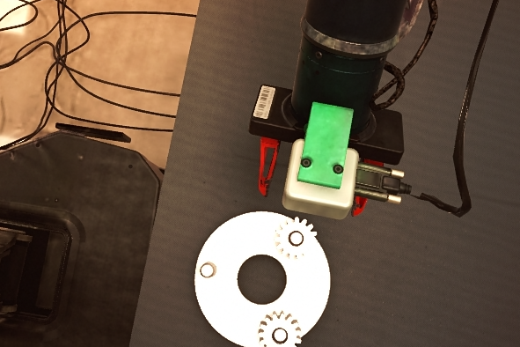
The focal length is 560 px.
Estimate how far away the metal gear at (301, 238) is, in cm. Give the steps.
Actual span ~ 3.7 cm
Edge pixels: (279, 236), (317, 240)
Apparent span = sqrt((317 - 279)**2 + (240 - 236)**2) = 38 px
Distance = focal length * actual span / apparent span = 560 * 3.7 / 38 = 54.5 cm
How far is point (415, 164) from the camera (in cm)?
57.9
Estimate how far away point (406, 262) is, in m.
0.57
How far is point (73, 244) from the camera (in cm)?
118.1
